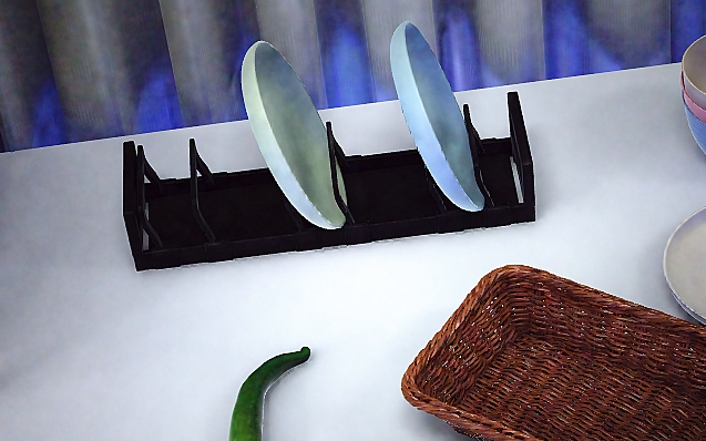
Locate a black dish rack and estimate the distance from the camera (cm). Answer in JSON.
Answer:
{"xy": [381, 197], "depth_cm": 220.5}

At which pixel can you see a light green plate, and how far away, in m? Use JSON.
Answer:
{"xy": [289, 147], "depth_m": 2.175}

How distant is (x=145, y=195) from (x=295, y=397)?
1.070 feet

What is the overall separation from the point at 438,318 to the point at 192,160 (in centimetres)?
29.3

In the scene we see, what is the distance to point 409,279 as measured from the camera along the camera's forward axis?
2.122 m

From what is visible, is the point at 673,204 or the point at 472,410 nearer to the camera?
the point at 472,410

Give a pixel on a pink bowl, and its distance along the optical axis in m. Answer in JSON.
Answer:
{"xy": [699, 112], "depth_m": 2.135}

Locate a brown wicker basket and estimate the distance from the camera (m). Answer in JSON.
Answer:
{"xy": [612, 308], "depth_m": 1.975}

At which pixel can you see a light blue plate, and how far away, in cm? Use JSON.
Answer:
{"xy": [446, 126], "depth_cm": 222.3}

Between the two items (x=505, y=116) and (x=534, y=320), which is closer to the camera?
(x=534, y=320)

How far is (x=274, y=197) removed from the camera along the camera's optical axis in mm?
2222

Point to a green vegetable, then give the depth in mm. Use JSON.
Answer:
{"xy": [246, 413], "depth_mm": 1965}

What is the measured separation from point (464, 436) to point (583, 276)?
22.8 cm

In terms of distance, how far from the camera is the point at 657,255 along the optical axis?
211.3 centimetres

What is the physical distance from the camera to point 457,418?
74.54 inches

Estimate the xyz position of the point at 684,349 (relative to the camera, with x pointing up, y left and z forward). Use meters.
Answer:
(-0.112, -0.288, 1.942)

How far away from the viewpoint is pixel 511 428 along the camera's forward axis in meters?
1.945

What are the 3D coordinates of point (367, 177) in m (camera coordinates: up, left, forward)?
(0.043, -0.014, 2.231)

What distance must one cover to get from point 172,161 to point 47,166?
0.431 ft

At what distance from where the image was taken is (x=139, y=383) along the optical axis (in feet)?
6.732

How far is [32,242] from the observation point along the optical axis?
222.0cm

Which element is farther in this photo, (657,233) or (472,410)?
(657,233)

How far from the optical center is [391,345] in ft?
6.749
